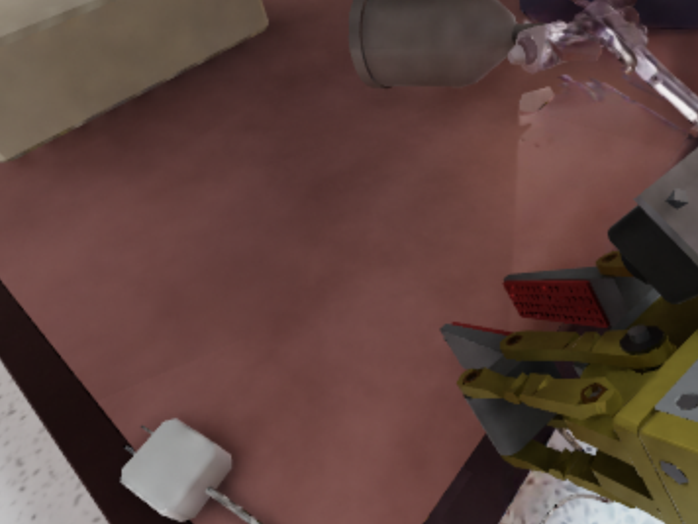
Relative to the camera, the charger cable @ [232, 505] sits at a depth of 9.1 in.
Measured from the camera, the white charger @ [163, 462] is 9.5 in away.
The estimated distance from the charger cable @ [232, 505] to the white charger @ [163, 462] is 1.7 in.
Between point [595, 413] and point [675, 415], the greater distance from the camera belongs to point [595, 413].
